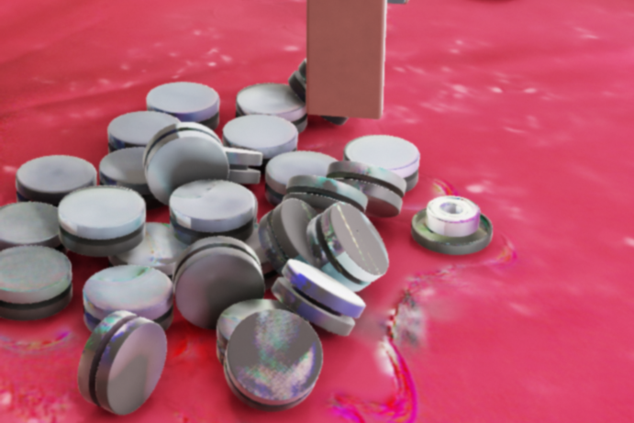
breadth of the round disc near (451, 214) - 34mm
